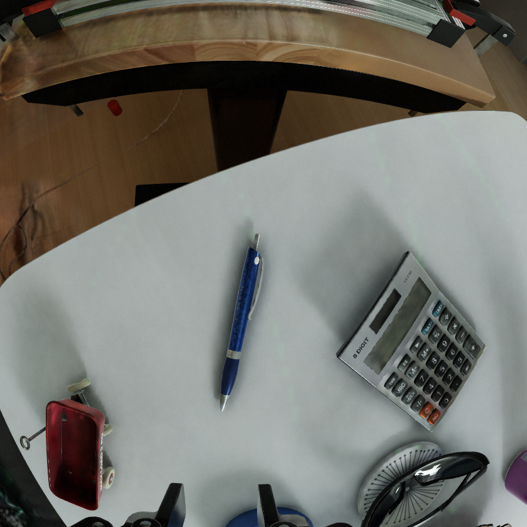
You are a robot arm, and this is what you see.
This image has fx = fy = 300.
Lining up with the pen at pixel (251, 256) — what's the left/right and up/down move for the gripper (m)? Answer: 0.020 to the right / 0.142 up
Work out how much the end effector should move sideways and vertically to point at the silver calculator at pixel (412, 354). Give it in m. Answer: 0.153 to the right / 0.063 up
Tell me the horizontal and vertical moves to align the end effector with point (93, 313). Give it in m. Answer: 0.111 to the left / 0.099 up
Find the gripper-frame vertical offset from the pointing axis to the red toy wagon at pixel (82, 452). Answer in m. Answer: 0.021 down
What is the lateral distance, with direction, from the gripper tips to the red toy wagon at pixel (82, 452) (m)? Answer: 0.121 to the left
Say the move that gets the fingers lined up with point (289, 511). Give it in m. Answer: 0.057 to the right / 0.085 down
